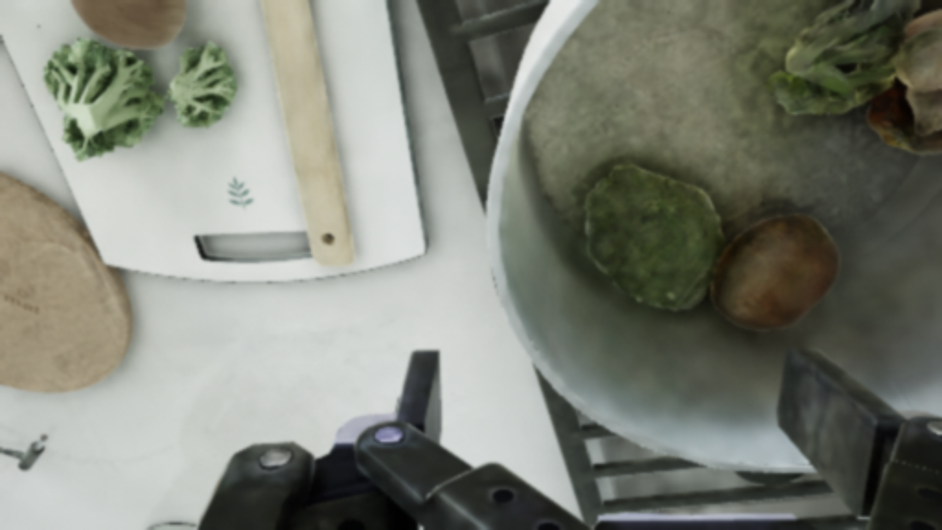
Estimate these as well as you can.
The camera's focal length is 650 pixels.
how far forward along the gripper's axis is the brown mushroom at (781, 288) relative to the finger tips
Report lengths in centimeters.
9.9
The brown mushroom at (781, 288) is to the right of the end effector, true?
Yes.
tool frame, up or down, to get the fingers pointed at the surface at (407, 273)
down
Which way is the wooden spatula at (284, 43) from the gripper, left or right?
left
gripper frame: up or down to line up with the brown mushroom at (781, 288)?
down
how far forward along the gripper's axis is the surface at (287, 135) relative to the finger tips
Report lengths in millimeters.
197
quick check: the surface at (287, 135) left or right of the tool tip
left
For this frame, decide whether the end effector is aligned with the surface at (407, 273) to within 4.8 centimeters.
No.
